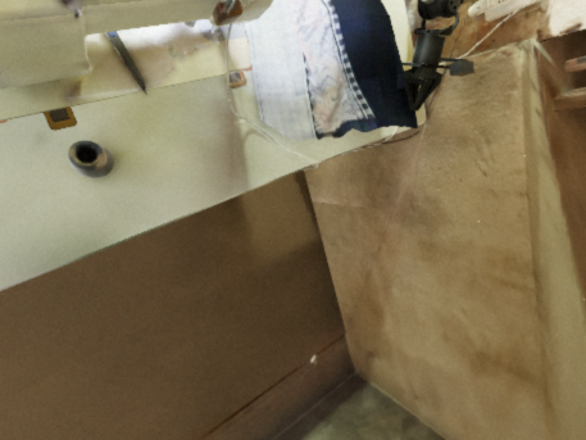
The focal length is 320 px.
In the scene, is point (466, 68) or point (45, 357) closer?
point (466, 68)

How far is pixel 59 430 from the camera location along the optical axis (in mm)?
1275

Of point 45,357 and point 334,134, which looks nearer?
point 334,134

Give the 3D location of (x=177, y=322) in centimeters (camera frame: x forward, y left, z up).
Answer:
(145.6, 52.1, -45.0)

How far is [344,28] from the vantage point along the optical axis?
0.666 meters

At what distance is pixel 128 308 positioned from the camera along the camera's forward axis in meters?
1.342

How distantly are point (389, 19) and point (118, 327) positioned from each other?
1.442m

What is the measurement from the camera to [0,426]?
1176 mm

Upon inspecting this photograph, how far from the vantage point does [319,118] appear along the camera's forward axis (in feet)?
2.355

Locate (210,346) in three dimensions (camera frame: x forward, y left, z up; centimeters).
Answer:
(155.5, 39.3, -59.1)

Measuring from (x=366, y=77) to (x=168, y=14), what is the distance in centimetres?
44.4

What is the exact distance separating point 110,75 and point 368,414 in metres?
1.922

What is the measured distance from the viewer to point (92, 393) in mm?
1318

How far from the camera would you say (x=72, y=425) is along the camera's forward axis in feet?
4.251

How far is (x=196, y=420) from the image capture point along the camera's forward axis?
1.566m

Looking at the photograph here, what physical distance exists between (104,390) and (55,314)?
1.249 feet

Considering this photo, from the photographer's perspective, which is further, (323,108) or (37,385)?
(37,385)
